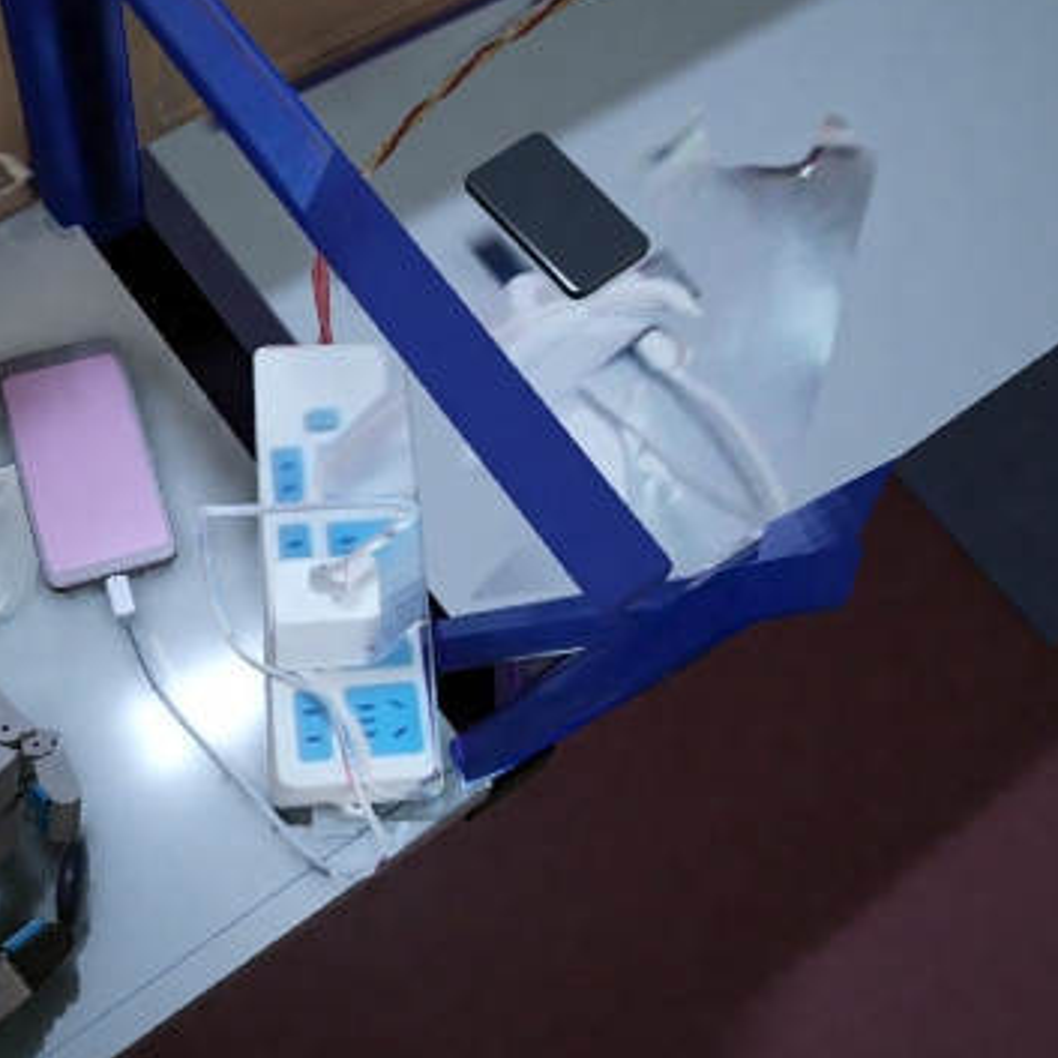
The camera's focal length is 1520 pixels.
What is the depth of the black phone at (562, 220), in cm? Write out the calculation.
Real size ≈ 9.9 cm
Endpoints: (497, 156), (617, 275)
Size in pixels = √((617 − 497)² + (275 − 156)²) = 169 px
Distance = focal length × real size / size in pixels = 1520 × 9.9 / 169 = 89.0 cm
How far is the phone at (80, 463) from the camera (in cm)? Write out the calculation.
Real size ≈ 6.6 cm
Endpoints: (18, 480), (149, 445)
Size in pixels = √((149 − 18)² + (480 − 445)²) = 136 px
Distance = focal length × real size / size in pixels = 1520 × 6.6 / 136 = 73.8 cm
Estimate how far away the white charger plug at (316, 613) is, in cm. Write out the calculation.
Real size ≈ 4.6 cm
Endpoints: (272, 615), (380, 611)
Size in pixels = √((380 − 272)² + (615 − 611)²) = 108 px
Distance = focal length × real size / size in pixels = 1520 × 4.6 / 108 = 64.7 cm
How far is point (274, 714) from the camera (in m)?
0.693
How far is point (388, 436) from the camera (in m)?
0.760
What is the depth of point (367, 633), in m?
0.662
